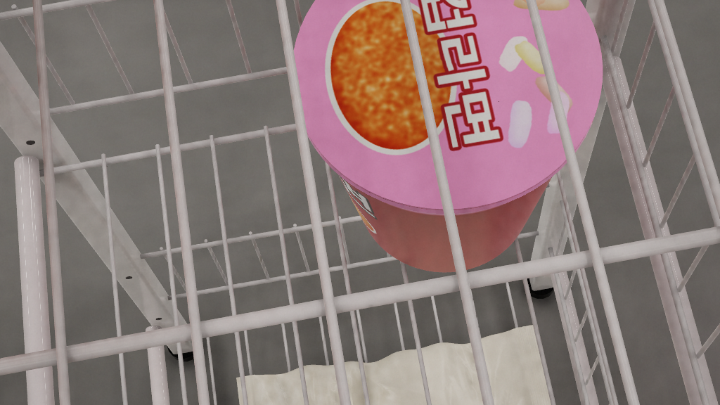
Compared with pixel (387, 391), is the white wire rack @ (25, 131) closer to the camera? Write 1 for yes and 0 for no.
1
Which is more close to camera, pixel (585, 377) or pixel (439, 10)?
Pixel (439, 10)
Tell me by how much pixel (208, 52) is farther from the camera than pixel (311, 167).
Approx. 690mm
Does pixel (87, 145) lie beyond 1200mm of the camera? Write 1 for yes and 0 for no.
0
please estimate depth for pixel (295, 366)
Approx. 812mm
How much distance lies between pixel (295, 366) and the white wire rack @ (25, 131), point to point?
Approx. 360mm
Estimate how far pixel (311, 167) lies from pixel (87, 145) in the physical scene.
Approx. 694mm
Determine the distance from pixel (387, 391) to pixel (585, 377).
Approx. 121mm
